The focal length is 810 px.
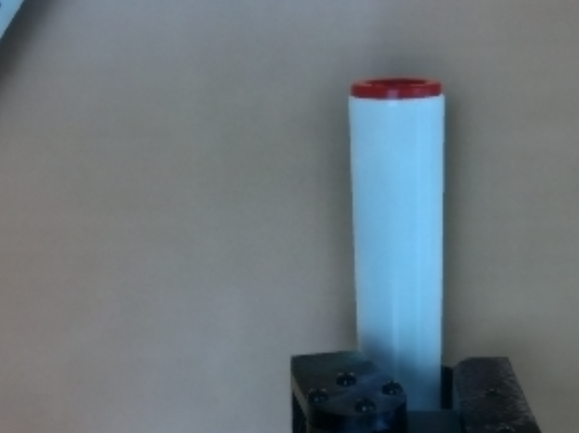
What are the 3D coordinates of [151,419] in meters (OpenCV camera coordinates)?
(-0.034, 0.051, 0.203)

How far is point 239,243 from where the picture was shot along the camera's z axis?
190mm

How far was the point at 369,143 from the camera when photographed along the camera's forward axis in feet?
0.500

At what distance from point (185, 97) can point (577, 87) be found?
8.5cm

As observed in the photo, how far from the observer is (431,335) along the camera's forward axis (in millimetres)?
163

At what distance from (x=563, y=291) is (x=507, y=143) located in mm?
38

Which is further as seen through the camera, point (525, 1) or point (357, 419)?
point (525, 1)

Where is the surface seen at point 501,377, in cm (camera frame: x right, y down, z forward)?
(3.7, 2.8, 13.7)

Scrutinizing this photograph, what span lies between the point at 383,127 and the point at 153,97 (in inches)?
2.26

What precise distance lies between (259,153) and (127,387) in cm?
6.7

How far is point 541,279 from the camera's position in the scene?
18.5 cm

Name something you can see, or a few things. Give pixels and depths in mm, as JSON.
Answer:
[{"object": "red capped pen", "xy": [379, 213], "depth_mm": 155}]

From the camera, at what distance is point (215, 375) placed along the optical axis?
0.652 feet

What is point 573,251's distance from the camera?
0.182 meters

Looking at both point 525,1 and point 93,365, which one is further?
point 93,365

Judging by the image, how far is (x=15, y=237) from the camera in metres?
0.194

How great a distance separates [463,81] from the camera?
6.91 inches

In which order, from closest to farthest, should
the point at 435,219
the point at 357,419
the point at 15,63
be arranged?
1. the point at 357,419
2. the point at 435,219
3. the point at 15,63
